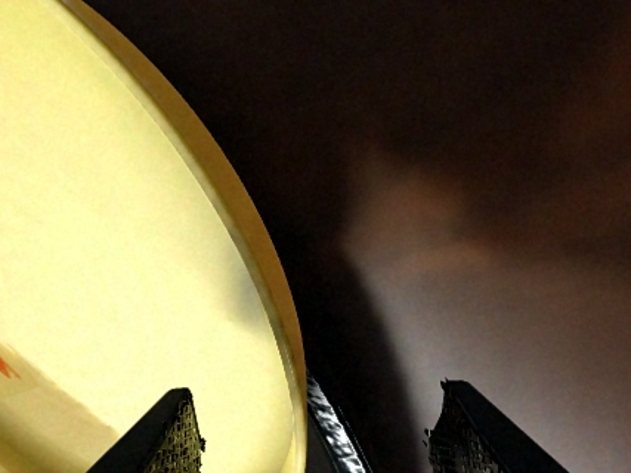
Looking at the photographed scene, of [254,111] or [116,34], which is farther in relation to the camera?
[254,111]

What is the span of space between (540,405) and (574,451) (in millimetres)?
15

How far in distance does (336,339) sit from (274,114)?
0.212ft

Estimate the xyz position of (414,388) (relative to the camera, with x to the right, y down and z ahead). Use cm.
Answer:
(2.8, 4.2, 13.2)

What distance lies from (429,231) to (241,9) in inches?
2.88

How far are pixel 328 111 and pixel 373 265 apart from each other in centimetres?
4.2

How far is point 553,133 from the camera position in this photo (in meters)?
0.106

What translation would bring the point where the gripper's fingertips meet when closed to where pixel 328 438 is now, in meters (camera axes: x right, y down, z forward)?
(0.004, 0.015, 0.022)

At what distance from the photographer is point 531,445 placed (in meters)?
0.064

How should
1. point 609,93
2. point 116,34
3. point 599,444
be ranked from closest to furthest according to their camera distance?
point 116,34 < point 609,93 < point 599,444

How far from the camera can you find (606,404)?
0.119 m

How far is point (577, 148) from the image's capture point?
106 millimetres

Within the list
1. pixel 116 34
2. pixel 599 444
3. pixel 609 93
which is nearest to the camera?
pixel 116 34

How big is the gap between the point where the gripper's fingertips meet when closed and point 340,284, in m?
0.046

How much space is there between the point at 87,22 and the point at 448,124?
78 millimetres

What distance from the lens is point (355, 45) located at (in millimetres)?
113

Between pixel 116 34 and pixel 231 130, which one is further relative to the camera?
pixel 231 130

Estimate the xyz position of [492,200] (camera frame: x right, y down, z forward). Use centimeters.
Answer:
(4.2, -0.9, 11.4)

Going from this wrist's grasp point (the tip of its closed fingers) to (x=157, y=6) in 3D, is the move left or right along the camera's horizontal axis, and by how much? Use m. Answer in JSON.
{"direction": "left", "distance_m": 0.042}

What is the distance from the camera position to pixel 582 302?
114mm

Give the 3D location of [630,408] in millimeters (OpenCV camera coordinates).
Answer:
(77, 42, 117)

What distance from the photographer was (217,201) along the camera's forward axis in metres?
0.071

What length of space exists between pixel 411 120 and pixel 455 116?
10 millimetres

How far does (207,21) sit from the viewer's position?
121 millimetres

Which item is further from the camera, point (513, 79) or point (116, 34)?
point (513, 79)

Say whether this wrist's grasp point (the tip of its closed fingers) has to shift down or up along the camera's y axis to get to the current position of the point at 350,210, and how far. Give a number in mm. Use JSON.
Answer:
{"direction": "up", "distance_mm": 40}

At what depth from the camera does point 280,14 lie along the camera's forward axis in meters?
0.116
